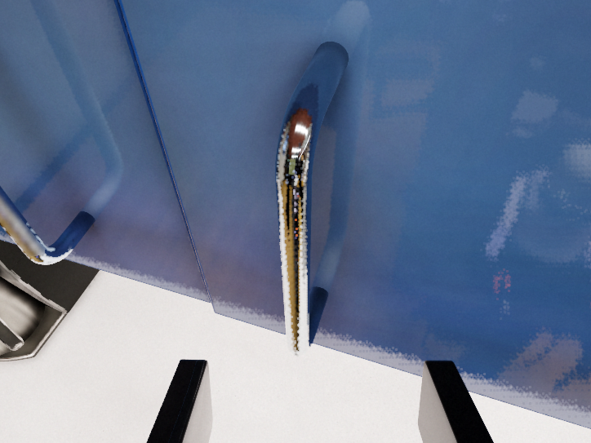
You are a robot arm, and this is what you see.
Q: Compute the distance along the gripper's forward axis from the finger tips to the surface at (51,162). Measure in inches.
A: The axial distance from the jaws to the surface at (51,162) is 2.7in.
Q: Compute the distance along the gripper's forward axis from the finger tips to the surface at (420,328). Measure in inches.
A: The axial distance from the jaws to the surface at (420,328) is 1.9in.
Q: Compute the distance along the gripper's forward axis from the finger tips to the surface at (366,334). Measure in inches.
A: The axial distance from the jaws to the surface at (366,334) is 2.5in.
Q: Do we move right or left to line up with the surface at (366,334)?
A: Aligning the TCP with the surface at (366,334) requires a shift to the right.
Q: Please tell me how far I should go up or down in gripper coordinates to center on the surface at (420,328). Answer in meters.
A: The gripper's vertical error to the surface at (420,328), expressed in its own frame, is 0.016m down.
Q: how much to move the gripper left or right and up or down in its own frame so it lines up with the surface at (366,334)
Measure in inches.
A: In the gripper frame, pointing the fingers straight at the surface at (366,334) calls for a shift of 0.9in right and 1.1in down.
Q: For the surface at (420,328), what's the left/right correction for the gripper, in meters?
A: The sideways correction needed to align the end effector with the surface at (420,328) is 0.041m right.
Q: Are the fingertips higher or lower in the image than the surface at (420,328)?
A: The fingertips are lower in the image.
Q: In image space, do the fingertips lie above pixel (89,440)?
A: Yes.
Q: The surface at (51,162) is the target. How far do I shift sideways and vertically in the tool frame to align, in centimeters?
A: In the end effector's frame, pointing the fingers straight at the surface at (51,162) calls for a shift of 9.9cm left and 4.3cm up.
